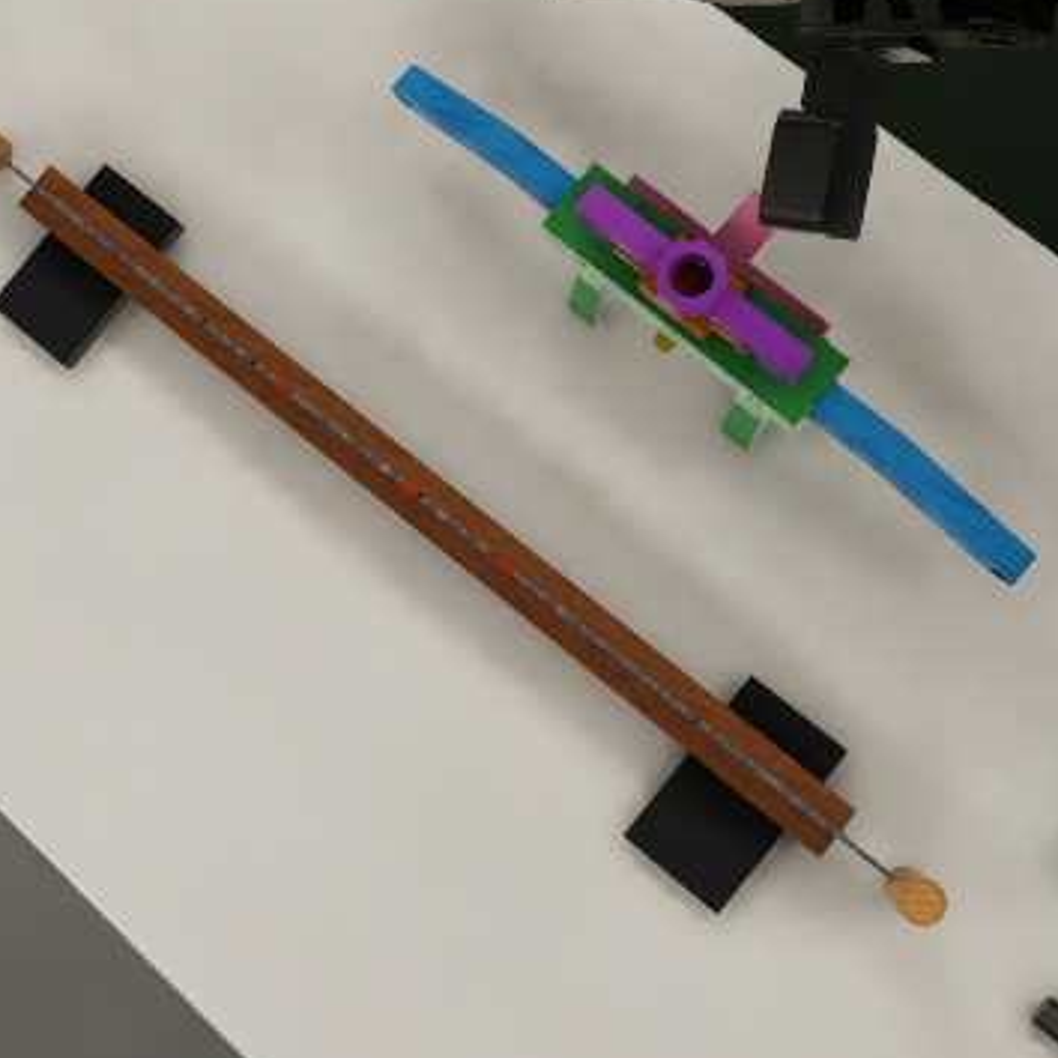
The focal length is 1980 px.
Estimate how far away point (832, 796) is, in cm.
98.6
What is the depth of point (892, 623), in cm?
102.3
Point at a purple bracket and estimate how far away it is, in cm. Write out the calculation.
Location: (733, 318)
Edges: (594, 184), (797, 379)
Size in the image = √((797 - 594)² + (379 - 184)²) = 281 px
True size ≈ 13.4 cm
Distance = focal length · true size / size in the image = 1980 · 13.4 / 281 = 94.4 cm
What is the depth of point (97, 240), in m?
1.128
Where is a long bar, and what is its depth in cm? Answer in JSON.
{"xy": [112, 258], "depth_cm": 112.4}
